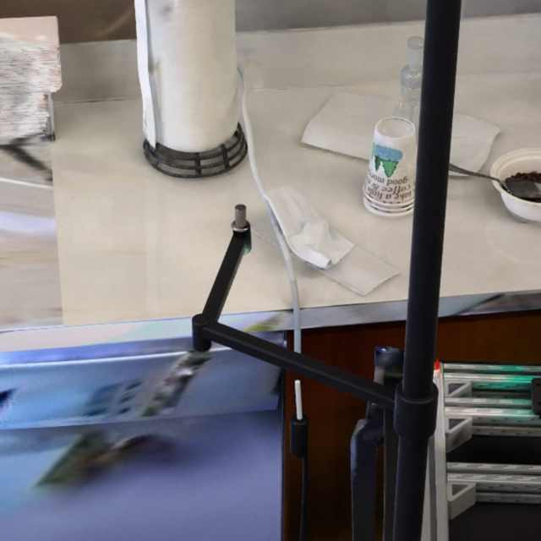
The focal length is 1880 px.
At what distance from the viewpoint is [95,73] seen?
3.113m

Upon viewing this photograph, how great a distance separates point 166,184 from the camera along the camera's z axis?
2943mm

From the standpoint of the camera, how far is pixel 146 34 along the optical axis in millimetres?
2832

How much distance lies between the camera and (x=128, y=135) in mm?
3054

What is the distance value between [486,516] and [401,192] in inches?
22.74

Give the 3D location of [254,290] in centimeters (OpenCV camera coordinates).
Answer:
(-2.4, 2.9, 272.9)

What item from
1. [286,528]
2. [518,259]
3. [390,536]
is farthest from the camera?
[286,528]

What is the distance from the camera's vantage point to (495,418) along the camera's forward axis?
2601 millimetres

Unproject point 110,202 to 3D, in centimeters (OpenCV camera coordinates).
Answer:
(-24.8, -10.5, 290.4)

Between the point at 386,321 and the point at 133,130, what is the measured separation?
59.1 centimetres

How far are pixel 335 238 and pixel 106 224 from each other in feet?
1.147

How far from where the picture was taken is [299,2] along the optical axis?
309.2 centimetres

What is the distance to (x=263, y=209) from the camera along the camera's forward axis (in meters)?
2.891

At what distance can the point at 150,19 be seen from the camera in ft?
9.239

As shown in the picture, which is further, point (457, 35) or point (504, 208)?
point (504, 208)

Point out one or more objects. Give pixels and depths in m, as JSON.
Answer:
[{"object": "black wire stand", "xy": [197, 168], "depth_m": 2.942}, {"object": "paper towel roll", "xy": [203, 106], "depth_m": 2.893}, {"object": "metal serving utensil", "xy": [521, 184], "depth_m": 2.888}, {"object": "crumpled white napkin", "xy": [305, 233], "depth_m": 2.759}, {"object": "white cable", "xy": [285, 254], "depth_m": 2.718}]

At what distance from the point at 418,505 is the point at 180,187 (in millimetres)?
844

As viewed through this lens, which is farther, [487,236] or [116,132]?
[116,132]
